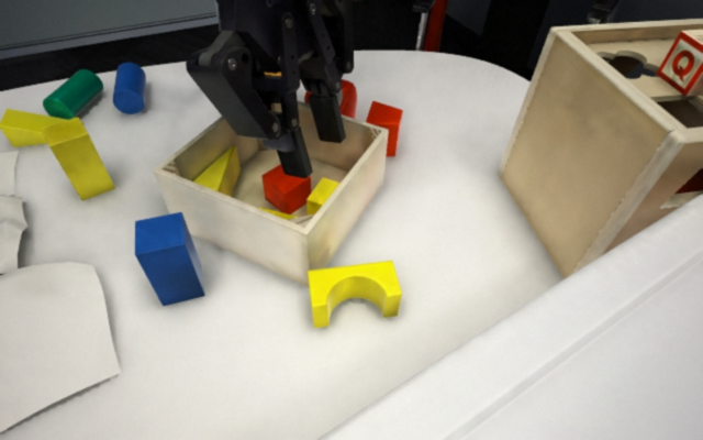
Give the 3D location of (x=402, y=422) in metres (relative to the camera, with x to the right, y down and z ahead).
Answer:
(0.017, 0.068, 0.145)

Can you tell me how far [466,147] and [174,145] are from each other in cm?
29.8

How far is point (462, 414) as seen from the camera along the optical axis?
0.483 ft

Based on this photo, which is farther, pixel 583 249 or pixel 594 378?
pixel 583 249

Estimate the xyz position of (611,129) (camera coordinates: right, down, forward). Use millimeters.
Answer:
(164, -57, 272)

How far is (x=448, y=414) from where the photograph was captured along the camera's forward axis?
147 millimetres

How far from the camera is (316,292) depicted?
0.285m

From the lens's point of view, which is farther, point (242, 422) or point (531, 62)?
point (531, 62)

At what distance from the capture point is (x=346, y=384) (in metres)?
0.276

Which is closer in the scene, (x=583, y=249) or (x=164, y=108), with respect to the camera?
(x=583, y=249)

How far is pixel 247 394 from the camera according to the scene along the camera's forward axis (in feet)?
0.883

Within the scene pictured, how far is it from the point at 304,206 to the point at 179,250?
0.420ft

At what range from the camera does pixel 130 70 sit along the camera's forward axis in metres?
0.475

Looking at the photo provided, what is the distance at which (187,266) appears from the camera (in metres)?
0.287

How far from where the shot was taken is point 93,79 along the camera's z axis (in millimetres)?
472

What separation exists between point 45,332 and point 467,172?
36.1cm

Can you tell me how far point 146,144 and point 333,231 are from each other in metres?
0.237
